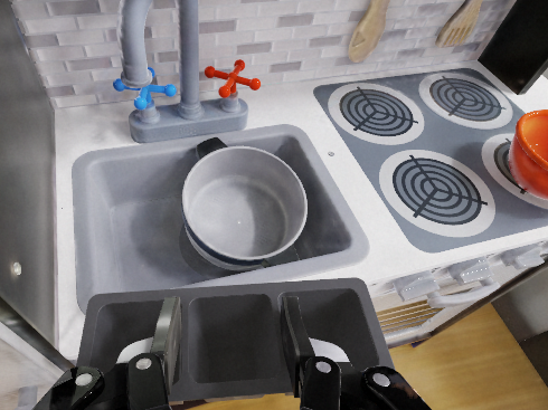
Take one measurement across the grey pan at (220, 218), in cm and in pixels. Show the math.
Physical size ≈ 12.4 cm
Edges: (181, 196), (306, 218)
Size in the image = √((306 − 181)² + (218 − 196)²) = 127 px
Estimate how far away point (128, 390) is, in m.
0.114
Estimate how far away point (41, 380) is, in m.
0.289
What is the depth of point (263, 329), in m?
0.191
